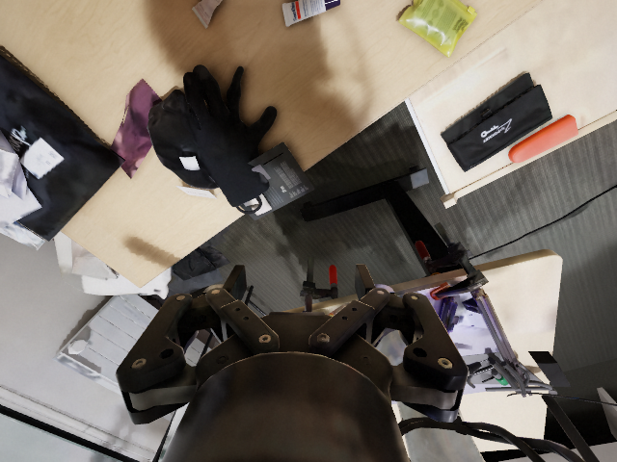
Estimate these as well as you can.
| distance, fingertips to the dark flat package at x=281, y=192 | 13.6 inches |
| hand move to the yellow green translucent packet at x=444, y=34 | 8.1 inches right, 9.9 inches up, 9.9 inches forward |
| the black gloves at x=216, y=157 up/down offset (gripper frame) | 3.1 inches up |
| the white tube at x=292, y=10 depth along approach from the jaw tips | 10.6 inches |
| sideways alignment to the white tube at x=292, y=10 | 0.7 inches left |
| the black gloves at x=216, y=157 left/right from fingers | 6.2 inches left |
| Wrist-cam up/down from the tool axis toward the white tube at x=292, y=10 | Up |
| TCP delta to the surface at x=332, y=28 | 1.7 inches right, 10.6 inches up, 10.9 inches forward |
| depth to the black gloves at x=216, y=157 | 17.7 inches |
